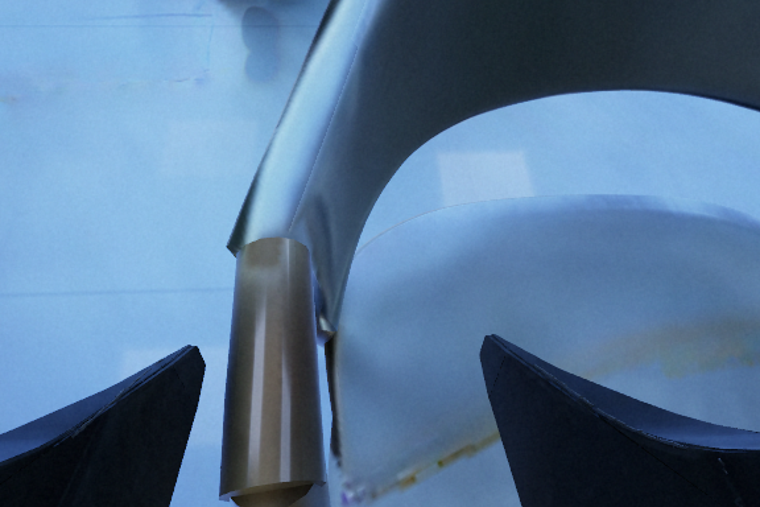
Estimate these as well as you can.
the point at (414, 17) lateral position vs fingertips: right 0.041 m
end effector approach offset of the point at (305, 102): 0.099 m
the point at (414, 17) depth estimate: 0.264 m
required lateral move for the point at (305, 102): left
